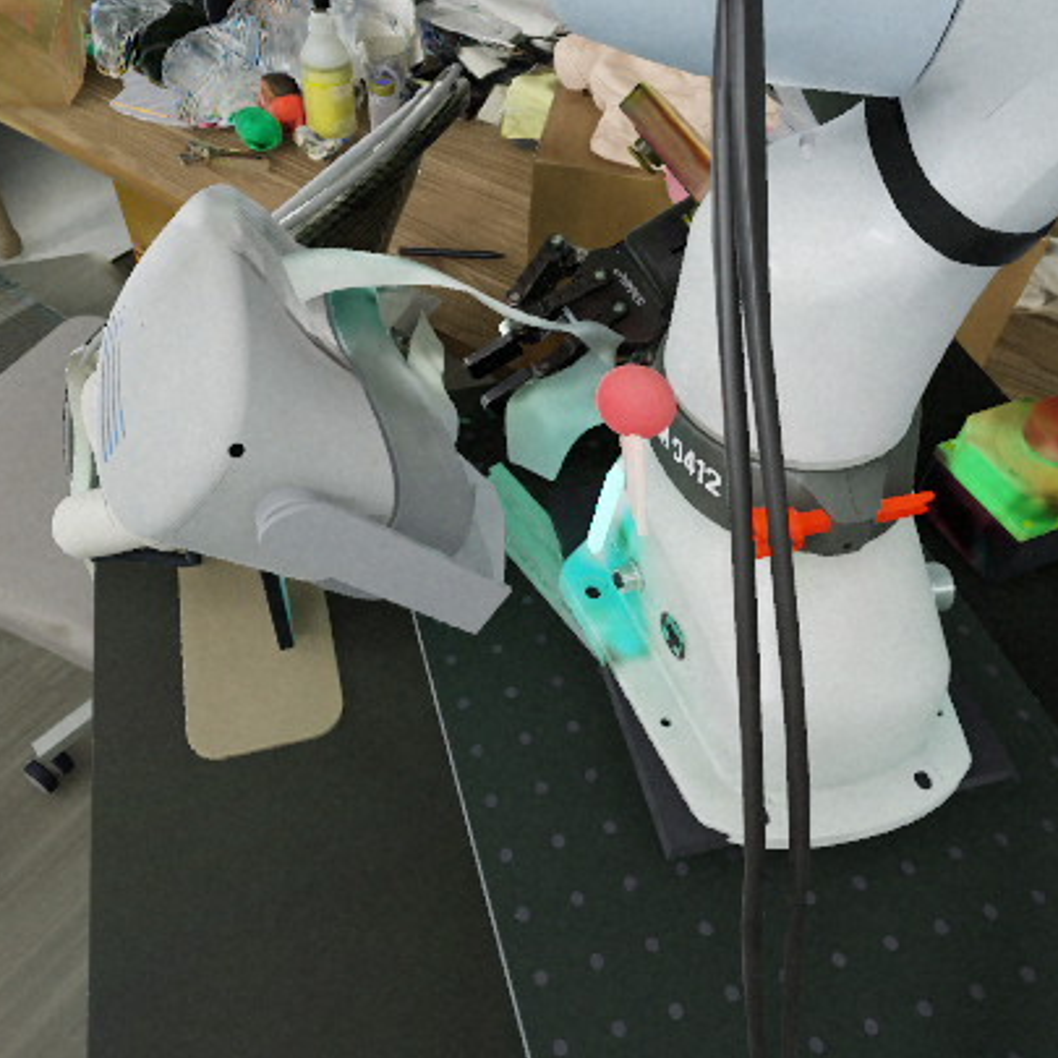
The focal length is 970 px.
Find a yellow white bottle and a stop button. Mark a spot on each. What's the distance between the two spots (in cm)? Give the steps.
Yellow white bottle: at (330, 61), depth ~ 132.3 cm
Stop button: at (1043, 484), depth ~ 53.7 cm
Difference in the image plane ~ 72.9 cm
Depth difference = 132.3 - 53.7 = 78.6 cm
Total distance = sqrt(difference in the image plane**2 + depth difference**2) = sqrt(72.9**2 + 78.6**2) = 107.2 cm
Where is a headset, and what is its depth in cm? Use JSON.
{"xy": [223, 346], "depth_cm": 35.8}
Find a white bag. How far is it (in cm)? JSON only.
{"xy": [374, 3], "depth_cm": 152.8}
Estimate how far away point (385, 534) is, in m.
0.374
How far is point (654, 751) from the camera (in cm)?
45.0
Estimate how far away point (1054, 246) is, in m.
1.239
